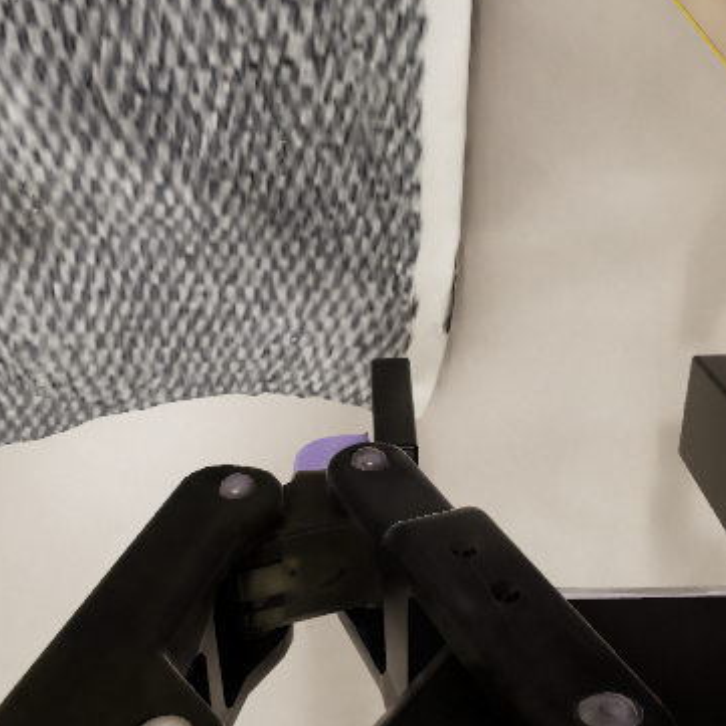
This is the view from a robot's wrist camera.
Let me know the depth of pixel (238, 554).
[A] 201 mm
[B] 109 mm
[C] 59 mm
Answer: [B] 109 mm
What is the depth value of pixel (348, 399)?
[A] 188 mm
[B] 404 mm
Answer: [A] 188 mm
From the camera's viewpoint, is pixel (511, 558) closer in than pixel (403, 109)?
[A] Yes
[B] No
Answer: [A] Yes
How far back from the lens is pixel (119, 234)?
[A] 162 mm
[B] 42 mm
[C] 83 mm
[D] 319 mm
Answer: [A] 162 mm
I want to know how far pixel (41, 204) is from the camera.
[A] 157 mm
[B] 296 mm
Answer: [A] 157 mm
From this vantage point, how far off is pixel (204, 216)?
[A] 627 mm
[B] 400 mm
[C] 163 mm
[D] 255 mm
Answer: [C] 163 mm
